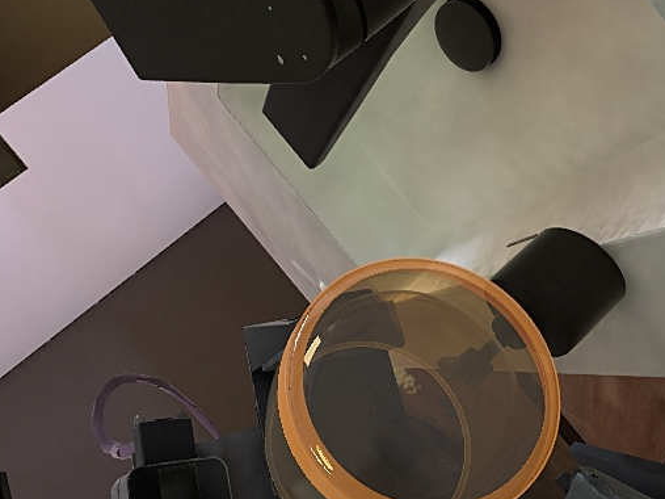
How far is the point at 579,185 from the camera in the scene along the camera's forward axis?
51.9 cm

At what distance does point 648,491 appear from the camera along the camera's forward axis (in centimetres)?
51.8

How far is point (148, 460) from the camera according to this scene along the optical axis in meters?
0.225

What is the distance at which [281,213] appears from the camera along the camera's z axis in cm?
90.0

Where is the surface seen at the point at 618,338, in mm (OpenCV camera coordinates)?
(202, 64, 444)

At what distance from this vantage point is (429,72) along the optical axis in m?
0.652

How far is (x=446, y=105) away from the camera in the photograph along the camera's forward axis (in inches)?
26.14

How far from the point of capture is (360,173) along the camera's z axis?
2.628 feet

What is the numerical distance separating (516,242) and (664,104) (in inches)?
6.21

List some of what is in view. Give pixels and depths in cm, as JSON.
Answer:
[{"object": "amber glass", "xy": [437, 380], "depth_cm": 13.7}, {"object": "black drain stopper", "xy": [459, 45], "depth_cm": 56.6}]

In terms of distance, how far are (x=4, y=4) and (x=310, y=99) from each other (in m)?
0.346

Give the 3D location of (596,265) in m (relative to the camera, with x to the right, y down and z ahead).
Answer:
(0.161, 0.011, 0.388)

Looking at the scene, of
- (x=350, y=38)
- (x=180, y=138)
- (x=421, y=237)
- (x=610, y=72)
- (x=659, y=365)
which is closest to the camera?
(x=350, y=38)

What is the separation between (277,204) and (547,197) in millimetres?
421

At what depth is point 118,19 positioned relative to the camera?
23.2cm

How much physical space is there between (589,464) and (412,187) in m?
0.380

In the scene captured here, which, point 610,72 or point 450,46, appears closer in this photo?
point 610,72

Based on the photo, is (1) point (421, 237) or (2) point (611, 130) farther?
(1) point (421, 237)
